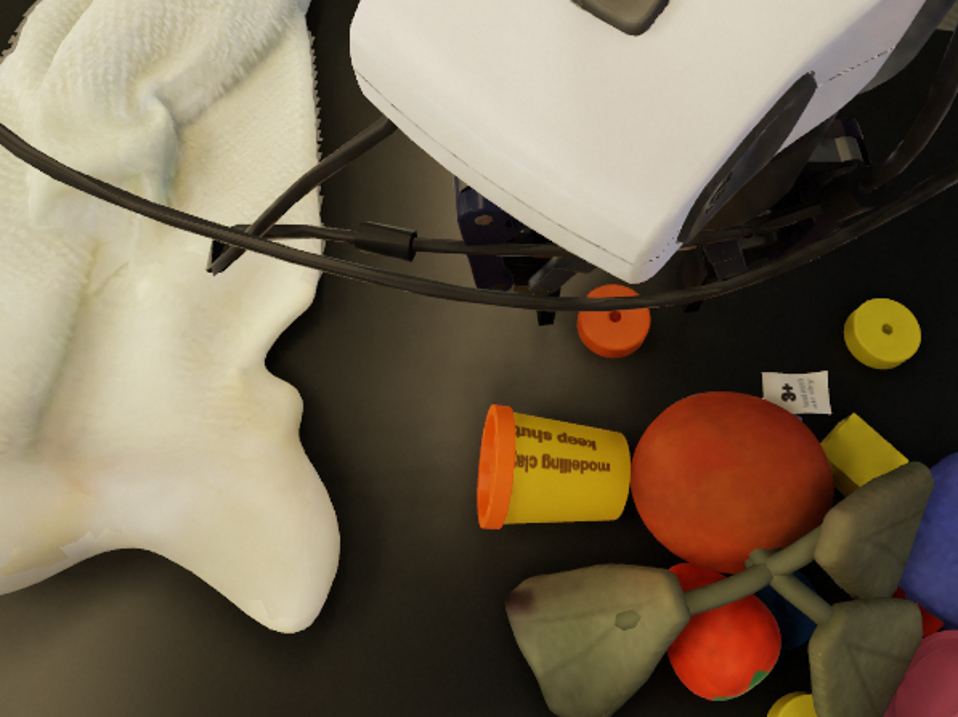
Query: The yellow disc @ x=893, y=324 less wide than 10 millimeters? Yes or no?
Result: no
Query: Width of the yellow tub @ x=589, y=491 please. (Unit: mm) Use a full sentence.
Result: To grasp the yellow tub @ x=589, y=491, the gripper must open about 48 millimeters.
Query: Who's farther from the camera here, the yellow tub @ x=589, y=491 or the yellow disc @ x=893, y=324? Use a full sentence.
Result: When the yellow tub @ x=589, y=491 and the yellow disc @ x=893, y=324 are compared by camera distance, the farther is the yellow disc.
